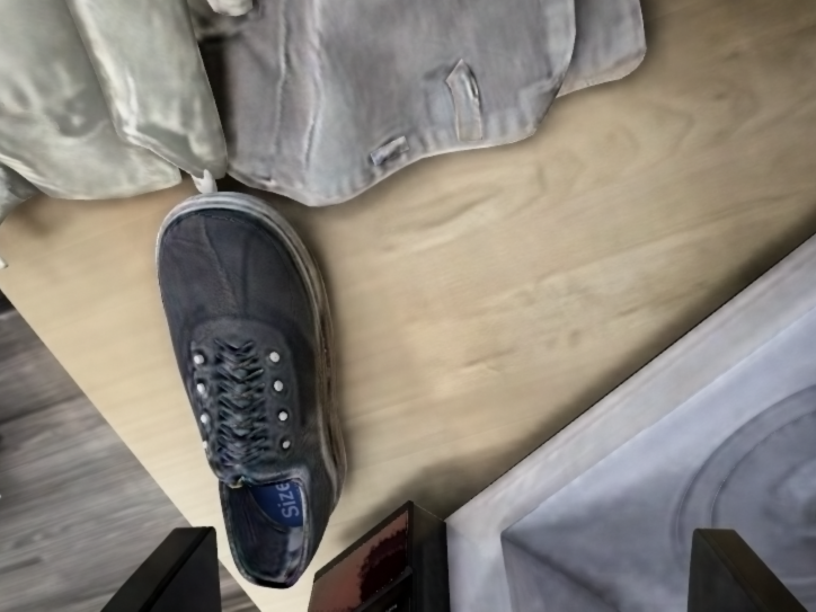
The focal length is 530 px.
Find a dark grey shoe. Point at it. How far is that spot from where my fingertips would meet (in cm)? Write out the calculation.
Where the fingertips would meet: pixel (450, 527), depth ≈ 11.1 cm
Dark grey shoe: pixel (260, 360), depth ≈ 26.8 cm
Ahead = object depth - fingertip depth = 26.8 - 11.1 = 15.7 cm
Right of the fingertips ≈ -9.2 cm
Down from the fingertips ≈ -1.4 cm
Straight-line distance = √(ahead² + right² + down²) = √(15.7² + (-9.2)² + (-1.4)²) = 18.3 cm
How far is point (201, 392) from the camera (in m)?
0.277
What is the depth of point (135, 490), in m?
1.505
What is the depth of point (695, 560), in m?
0.095
